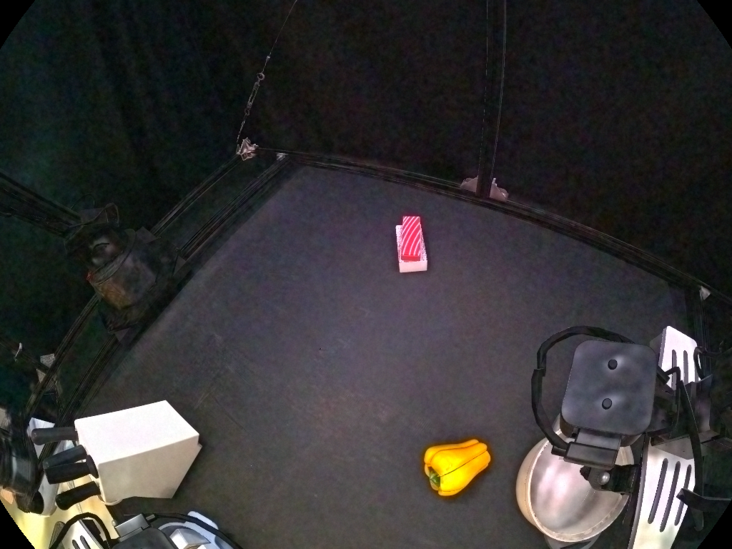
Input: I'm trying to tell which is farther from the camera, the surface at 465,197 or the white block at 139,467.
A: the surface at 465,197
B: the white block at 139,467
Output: A
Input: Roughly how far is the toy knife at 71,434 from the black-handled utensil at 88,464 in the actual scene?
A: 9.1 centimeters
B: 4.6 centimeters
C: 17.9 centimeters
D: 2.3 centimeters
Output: B
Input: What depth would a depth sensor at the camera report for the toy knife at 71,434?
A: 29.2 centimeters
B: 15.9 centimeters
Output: B
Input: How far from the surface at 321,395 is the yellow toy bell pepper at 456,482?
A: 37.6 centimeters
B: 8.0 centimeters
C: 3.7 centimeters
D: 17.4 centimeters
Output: D
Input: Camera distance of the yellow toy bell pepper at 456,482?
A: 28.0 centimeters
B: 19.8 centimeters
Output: B
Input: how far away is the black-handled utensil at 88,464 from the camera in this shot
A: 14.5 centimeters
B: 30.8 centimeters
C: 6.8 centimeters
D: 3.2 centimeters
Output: A
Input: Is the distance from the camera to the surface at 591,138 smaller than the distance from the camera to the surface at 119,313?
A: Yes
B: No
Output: A
